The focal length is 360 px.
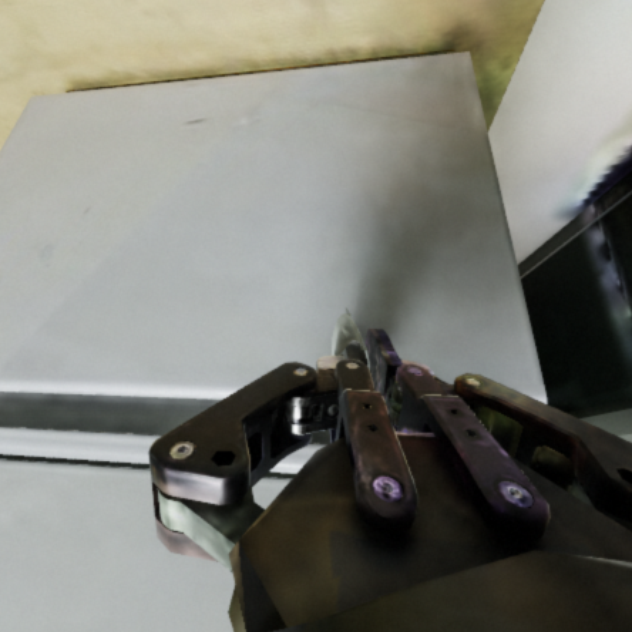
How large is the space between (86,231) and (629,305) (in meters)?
0.78

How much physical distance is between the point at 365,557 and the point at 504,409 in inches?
2.79

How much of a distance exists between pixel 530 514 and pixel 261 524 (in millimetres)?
50

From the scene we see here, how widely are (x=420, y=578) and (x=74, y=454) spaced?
0.19 m

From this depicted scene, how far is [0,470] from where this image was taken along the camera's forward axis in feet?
0.60

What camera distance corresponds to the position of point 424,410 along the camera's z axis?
0.10m

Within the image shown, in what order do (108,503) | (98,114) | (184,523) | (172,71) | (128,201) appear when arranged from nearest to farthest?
(184,523) < (108,503) < (128,201) < (98,114) < (172,71)

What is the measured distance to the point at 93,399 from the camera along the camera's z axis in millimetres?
204

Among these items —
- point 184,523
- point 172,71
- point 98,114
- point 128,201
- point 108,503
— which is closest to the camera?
point 184,523

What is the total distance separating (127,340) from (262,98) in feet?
0.70

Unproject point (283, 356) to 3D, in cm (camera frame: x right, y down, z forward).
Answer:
(-1.7, 2.1, 18.9)

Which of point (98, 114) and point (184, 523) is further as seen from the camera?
point (98, 114)

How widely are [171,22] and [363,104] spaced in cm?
19.0

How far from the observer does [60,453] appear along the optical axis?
18.1 centimetres

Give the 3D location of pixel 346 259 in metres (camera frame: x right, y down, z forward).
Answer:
(0.017, -0.033, 0.212)

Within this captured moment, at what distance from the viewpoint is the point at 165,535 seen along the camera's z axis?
83 millimetres

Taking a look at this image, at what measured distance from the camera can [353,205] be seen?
22.9 cm

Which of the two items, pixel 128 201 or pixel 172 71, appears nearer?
pixel 128 201

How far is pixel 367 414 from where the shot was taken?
9.3cm

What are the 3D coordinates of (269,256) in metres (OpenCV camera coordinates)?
(-0.028, -0.036, 0.218)

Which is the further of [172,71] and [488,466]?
[172,71]

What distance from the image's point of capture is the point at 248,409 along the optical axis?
0.319 ft

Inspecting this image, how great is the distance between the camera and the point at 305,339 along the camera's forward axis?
0.631 ft
